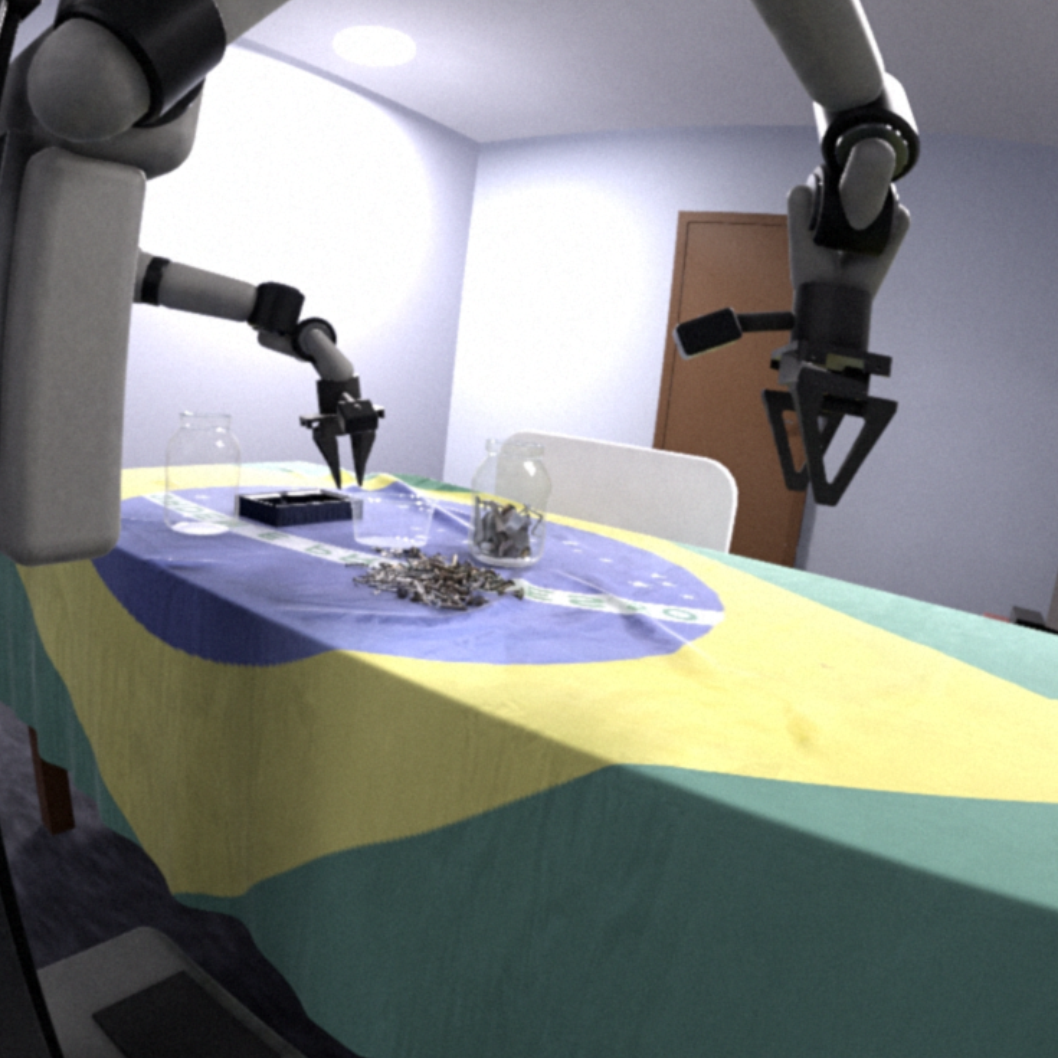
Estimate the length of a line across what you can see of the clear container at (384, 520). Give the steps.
True size ≈ 10.3 cm
Opposite edges: (352, 518), (430, 523)
Size in pixels = √((430 - 352)² + (523 - 518)²) = 78 px
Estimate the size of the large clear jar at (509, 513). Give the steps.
True size ≈ 16.1 cm
Opposite edges: (505, 566), (515, 440)
Size in pixels = √((515 - 505)² + (566 - 440)²) = 126 px
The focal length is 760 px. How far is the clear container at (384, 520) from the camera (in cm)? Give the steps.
Distance = focal length × true size / size in pixels = 760 × 10.3 / 78 = 100.4 cm
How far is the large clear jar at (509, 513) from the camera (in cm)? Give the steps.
Distance = focal length × true size / size in pixels = 760 × 16.1 / 126 = 97.1 cm
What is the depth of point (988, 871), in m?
0.349
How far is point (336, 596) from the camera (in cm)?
76.7
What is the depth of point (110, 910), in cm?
118.0
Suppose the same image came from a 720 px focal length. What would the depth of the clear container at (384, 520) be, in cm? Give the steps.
Distance = focal length × true size / size in pixels = 720 × 10.3 / 78 = 95.1 cm
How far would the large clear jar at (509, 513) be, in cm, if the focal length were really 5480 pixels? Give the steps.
Distance = focal length × true size / size in pixels = 5480 × 16.1 / 126 = 700.2 cm
